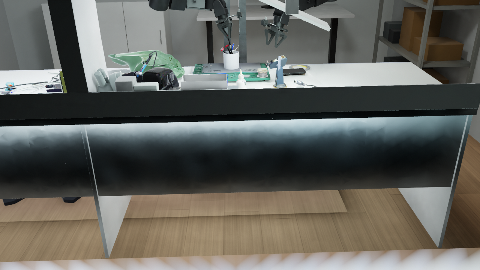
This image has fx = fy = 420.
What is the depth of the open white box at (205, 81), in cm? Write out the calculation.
Real size ≈ 18.9 cm
Opposite edges: (180, 82), (227, 81)
Size in pixels = √((227 - 180)² + (82 - 81)²) = 47 px
Depth = focal length · real size / size in pixels = 420 · 18.9 / 47 = 168.9 cm
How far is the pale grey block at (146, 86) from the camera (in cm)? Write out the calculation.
Real size ≈ 10.0 cm
Opposite edges: (133, 86), (158, 86)
Size in pixels = 158 - 133 = 25 px
Depth = focal length · real size / size in pixels = 420 · 10.0 / 25 = 168.0 cm
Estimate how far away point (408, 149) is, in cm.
188.5
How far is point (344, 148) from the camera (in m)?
1.875
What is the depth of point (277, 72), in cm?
204.2
